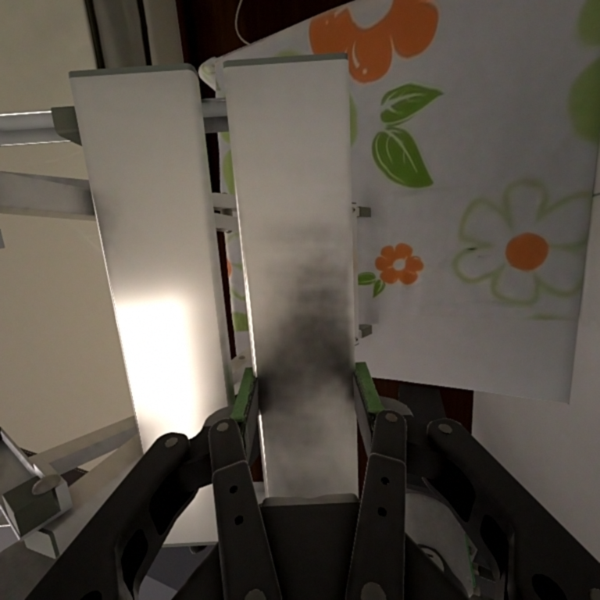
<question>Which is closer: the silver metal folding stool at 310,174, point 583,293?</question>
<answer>the silver metal folding stool at 310,174</answer>
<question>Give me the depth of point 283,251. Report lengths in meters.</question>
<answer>0.130 m</answer>
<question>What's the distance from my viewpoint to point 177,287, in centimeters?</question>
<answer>13.3 cm</answer>
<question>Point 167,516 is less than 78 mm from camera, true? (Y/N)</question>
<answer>N</answer>
